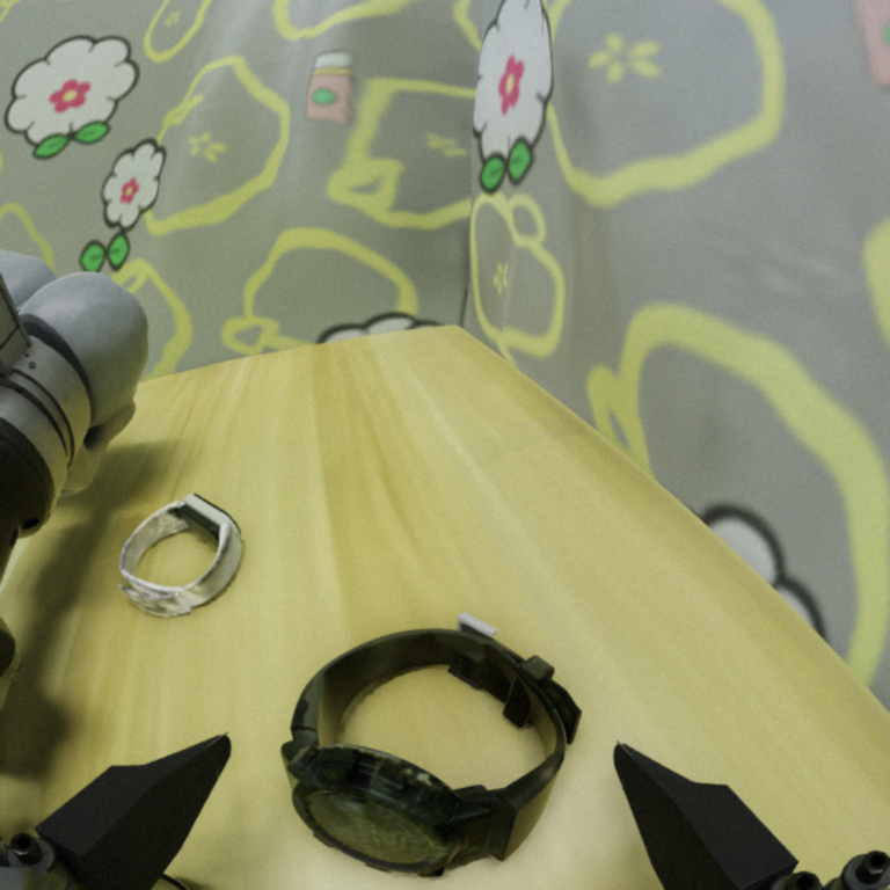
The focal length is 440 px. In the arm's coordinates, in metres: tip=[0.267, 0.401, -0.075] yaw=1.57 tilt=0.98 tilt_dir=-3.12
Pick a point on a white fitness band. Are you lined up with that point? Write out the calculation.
White fitness band: at (152, 526)
Going straight down, the gripper lands at: (425, 764)
Error right in the image: about -0.150 m
Error up in the image: about 0.101 m
Image right, in the arm's axes = (cos(yaw), sin(yaw)) = (cos(1.57), sin(1.57)) = (0.001, 1.000)
Image up, in the arm's axes = (-sin(yaw), cos(yaw)) = (-1.000, 0.001)
Move = error right * image right + error up * image up = -0.150 * (0.001, 1.000) + 0.101 * (-1.000, 0.001) = (-0.101, -0.150) m
New position = tip + move = (0.267, 0.401) + (-0.101, -0.150) = (0.166, 0.251) m
Distance to move = sqrt((-0.101)^2 + (-0.150)^2) = 0.181 m
Lined up (within 0.02 m)? 0.181 >= 0.02, so no
